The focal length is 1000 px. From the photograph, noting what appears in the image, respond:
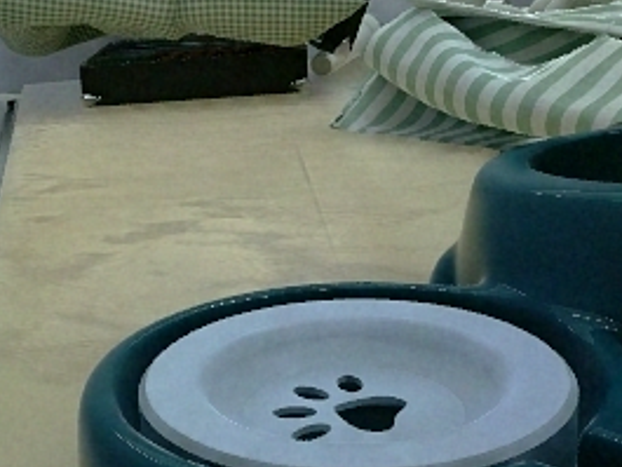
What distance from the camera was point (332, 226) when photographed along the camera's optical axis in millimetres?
448

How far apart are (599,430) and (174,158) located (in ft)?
1.540

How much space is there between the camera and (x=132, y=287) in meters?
0.375

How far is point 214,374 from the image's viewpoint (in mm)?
219

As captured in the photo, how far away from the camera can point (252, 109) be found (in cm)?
80.9

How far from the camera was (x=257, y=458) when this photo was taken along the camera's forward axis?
0.572 ft

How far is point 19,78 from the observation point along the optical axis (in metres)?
1.129

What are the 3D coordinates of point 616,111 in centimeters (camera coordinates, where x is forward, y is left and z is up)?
(53.3, -15.6, 6.3)

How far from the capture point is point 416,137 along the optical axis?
2.091 ft

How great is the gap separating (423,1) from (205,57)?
28.1 centimetres

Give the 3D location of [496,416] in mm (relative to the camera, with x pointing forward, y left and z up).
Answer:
(188, -33, -33)

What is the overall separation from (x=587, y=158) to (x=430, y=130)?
0.335 metres

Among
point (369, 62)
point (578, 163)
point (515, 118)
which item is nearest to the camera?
point (578, 163)

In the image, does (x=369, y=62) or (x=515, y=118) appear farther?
(x=369, y=62)

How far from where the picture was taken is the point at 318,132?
68.5cm

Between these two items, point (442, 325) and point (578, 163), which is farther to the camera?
point (578, 163)

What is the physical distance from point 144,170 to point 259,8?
0.280 metres
